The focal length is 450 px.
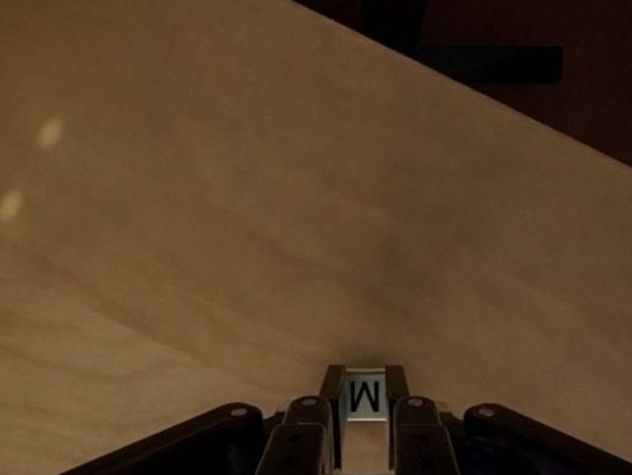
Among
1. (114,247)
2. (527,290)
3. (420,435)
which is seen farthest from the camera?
(114,247)

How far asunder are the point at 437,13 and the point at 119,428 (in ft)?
3.071

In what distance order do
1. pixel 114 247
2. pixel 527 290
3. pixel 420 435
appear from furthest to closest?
pixel 114 247 > pixel 527 290 > pixel 420 435

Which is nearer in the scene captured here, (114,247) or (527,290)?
(527,290)

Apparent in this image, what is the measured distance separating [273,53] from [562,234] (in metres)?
0.138

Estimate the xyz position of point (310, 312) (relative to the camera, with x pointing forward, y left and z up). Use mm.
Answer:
(183, 1, -30)

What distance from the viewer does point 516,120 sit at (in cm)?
17.1

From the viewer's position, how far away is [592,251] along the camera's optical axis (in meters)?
0.169

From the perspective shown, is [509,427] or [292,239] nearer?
[509,427]

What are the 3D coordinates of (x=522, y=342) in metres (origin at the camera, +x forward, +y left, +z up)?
(0.173, -0.085, -0.043)

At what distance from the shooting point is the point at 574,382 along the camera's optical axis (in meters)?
0.171

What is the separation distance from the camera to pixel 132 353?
0.632 ft

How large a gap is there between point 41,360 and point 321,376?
0.372 feet

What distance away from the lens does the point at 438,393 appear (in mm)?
178

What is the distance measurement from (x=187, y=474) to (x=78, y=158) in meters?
0.135

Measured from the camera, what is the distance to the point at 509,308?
173 mm

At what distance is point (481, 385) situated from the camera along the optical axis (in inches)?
6.91

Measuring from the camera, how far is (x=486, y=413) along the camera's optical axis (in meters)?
0.112

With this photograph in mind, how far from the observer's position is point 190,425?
115 millimetres

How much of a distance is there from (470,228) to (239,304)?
99mm

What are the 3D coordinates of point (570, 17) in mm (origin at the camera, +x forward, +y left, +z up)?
(854, -524, 451)

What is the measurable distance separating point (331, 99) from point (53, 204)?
0.391 feet
